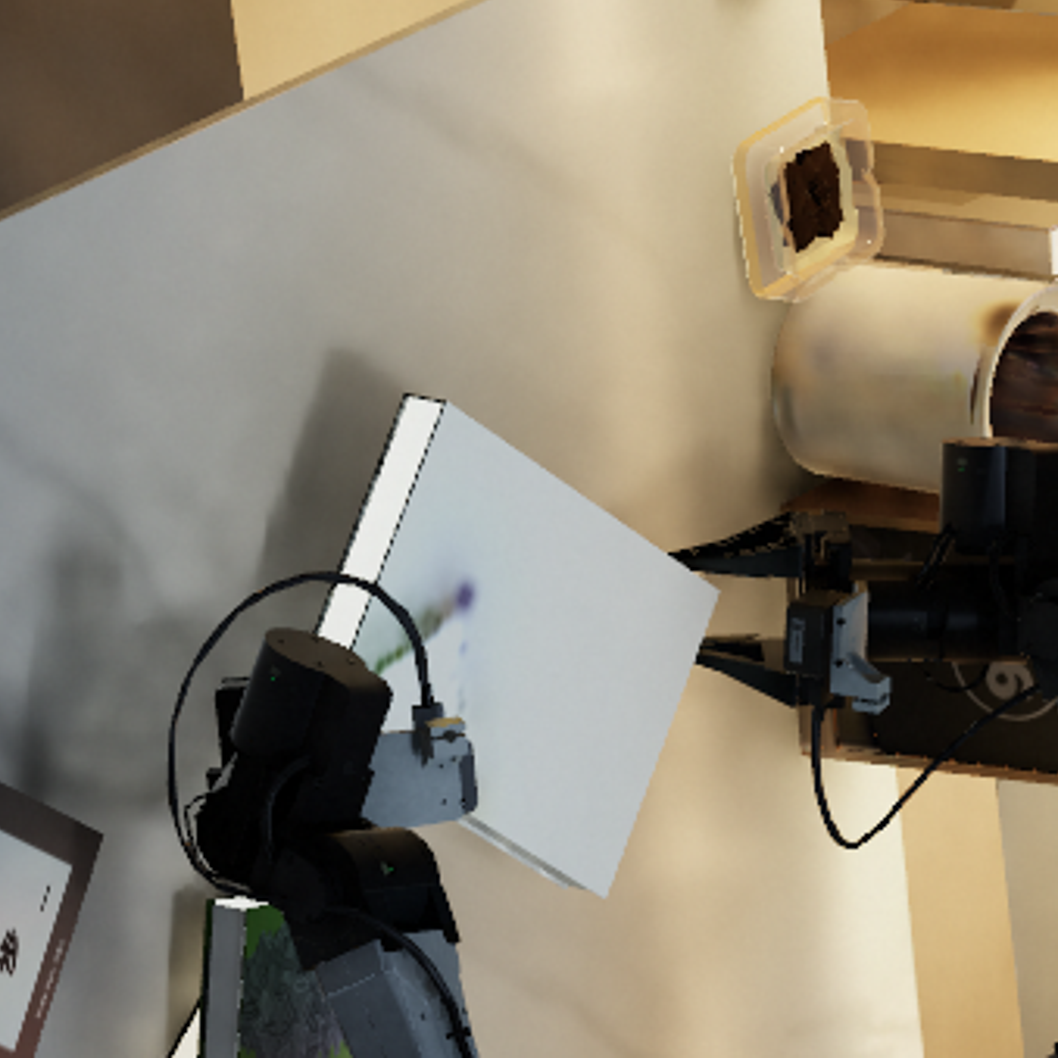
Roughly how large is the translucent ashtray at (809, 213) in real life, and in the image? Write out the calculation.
Actual size ~ 10.6 cm
Edge pixels: (795, 109), (820, 286)
Size in pixels = sqrt((820 - 795)**2 + (286 - 109)**2) = 179 px
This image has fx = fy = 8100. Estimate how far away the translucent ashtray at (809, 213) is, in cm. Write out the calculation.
Depth = focal length * actual size / size in pixels = 8100 * 10.6 / 179 = 479.7 cm
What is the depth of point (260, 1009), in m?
4.42
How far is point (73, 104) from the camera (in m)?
5.25
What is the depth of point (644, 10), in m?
4.68
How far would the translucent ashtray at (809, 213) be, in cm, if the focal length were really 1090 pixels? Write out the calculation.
Depth = focal length * actual size / size in pixels = 1090 * 10.6 / 179 = 64.5 cm
